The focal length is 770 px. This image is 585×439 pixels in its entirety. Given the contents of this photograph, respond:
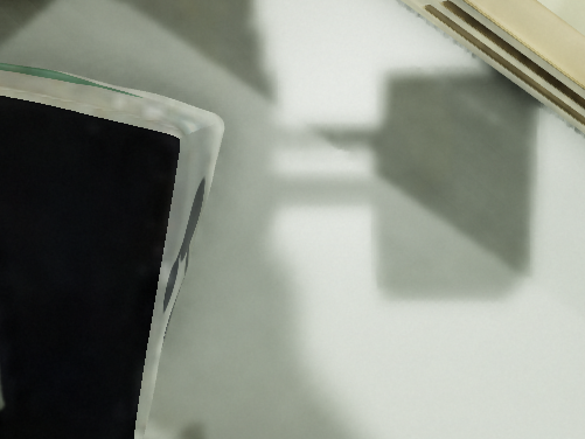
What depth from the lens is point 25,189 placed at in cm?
14.1

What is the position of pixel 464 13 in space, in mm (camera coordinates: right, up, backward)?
(41, 49, -184)

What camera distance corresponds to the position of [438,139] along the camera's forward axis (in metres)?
0.226

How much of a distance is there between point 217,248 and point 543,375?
10.8 cm

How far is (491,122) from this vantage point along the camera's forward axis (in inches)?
8.87

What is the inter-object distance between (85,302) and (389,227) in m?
0.109

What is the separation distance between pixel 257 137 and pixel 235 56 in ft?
0.078

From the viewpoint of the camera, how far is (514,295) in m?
0.237

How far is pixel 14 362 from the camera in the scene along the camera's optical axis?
14.8cm

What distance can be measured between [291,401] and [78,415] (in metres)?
0.100

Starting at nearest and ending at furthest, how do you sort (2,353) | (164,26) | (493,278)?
(2,353)
(164,26)
(493,278)

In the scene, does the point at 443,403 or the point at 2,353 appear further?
the point at 443,403

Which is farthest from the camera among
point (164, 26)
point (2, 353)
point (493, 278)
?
point (493, 278)

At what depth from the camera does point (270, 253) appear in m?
0.231

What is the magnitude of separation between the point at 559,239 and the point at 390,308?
0.054 m

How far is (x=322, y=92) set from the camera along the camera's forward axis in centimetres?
22.1

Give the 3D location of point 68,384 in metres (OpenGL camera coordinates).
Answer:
(-0.044, -0.032, -0.150)

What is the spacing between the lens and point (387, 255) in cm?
23.3

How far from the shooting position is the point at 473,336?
239mm

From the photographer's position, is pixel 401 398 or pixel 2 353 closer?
pixel 2 353

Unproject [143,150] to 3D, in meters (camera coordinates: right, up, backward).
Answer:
(-0.028, 0.013, -0.143)

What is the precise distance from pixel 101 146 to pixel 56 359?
4.3 cm

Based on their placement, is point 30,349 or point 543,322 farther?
point 543,322
